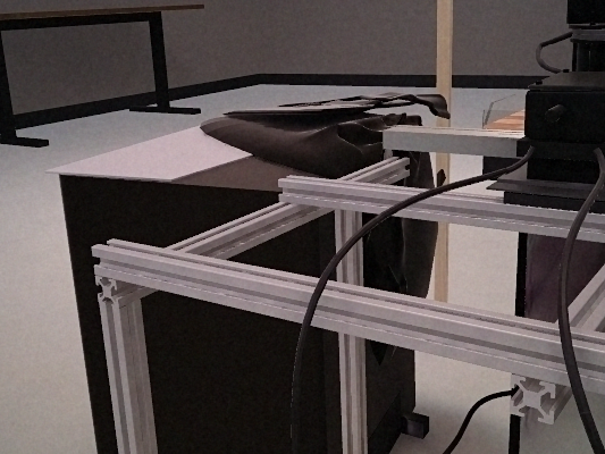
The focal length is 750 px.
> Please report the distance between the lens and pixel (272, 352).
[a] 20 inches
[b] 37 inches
b
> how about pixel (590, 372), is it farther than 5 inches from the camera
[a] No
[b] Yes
b
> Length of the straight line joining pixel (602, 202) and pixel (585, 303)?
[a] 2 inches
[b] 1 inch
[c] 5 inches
c
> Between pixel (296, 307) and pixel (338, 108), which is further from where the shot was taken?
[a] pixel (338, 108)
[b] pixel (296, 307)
a
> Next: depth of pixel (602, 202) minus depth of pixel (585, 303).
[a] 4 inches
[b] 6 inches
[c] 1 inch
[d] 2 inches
a
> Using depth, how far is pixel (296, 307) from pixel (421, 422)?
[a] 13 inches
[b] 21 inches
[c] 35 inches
c
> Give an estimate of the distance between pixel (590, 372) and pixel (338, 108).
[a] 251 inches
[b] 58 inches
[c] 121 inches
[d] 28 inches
d
